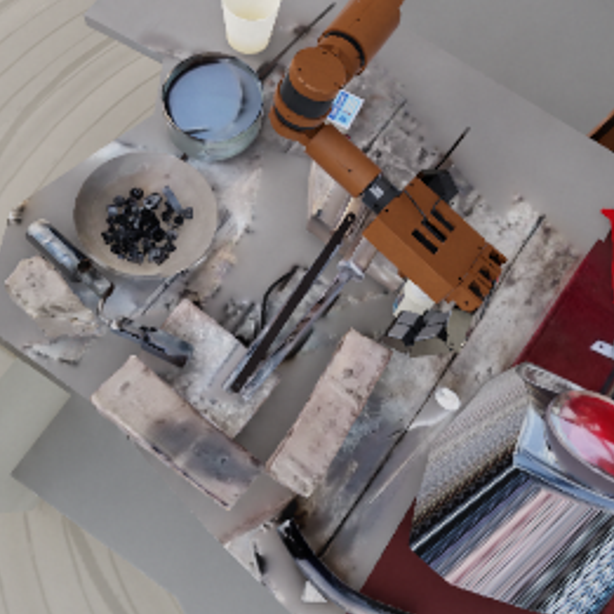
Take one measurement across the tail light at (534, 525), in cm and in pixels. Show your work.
Real size ~ 29.4 cm
Edge pixels: (501, 601), (595, 392)
Apparent size = sqrt((595 - 501)**2 + (601 - 392)**2) = 229 px
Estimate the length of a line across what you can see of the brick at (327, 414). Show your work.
Real size ~ 21.7 cm
Edge pixels: (284, 486), (373, 341)
Apparent size = sqrt((373 - 284)**2 + (486 - 341)**2) = 170 px
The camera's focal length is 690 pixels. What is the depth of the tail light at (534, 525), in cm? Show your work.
Distance from the camera = focal length * real size / apparent size = 690 * 29.4 / 229 = 88.6 cm
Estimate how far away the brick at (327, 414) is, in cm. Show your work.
Distance from the camera = focal length * real size / apparent size = 690 * 21.7 / 170 = 88.1 cm
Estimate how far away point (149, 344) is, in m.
0.911
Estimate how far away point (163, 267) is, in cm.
102.9
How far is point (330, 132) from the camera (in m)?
0.845
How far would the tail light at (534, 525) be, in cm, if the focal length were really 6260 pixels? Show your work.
Distance from the camera = focal length * real size / apparent size = 6260 * 29.4 / 229 = 803.7 cm
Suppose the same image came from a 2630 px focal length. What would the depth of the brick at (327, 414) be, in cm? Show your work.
Distance from the camera = focal length * real size / apparent size = 2630 * 21.7 / 170 = 335.7 cm
